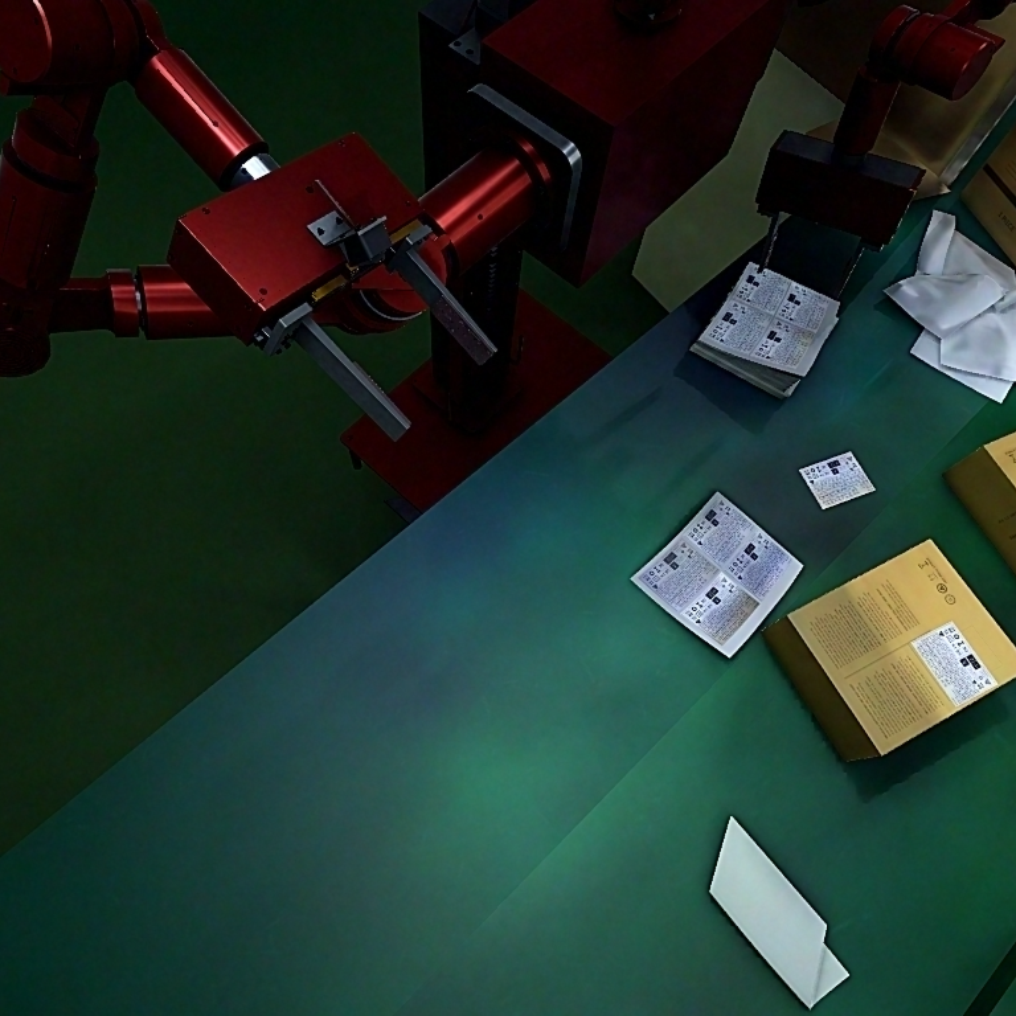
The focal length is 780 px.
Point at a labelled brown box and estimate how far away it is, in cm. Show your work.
Position in the image: (914, 675)
Edges: (805, 702), (978, 600)
Span in the image = sqrt((978 - 805)^2 + (702 - 600)^2) = 201 px
Real span: about 22.7 cm
Distance from the camera = focal length * real span / span in the image = 780 * 22.7 / 201 = 88.1 cm
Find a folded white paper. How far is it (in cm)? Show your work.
Position in the image: (758, 883)
Edges: (745, 935), (796, 890)
Span in the image = sqrt((796 - 745)^2 + (935 - 890)^2) = 68 px
Real span: about 7.3 cm
Distance from the camera = focal length * real span / span in the image = 780 * 7.3 / 68 = 83.7 cm
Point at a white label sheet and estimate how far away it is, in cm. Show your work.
Position in the image: (679, 580)
Edges: (657, 595), (700, 553)
Span in the image = sqrt((700 - 657)^2 + (595 - 553)^2) = 60 px
Real span: about 8.1 cm
Distance from the camera = focal length * real span / span in the image = 780 * 8.1 / 60 = 105.3 cm
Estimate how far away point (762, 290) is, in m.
1.138
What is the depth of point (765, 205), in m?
0.955
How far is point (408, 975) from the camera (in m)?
0.819
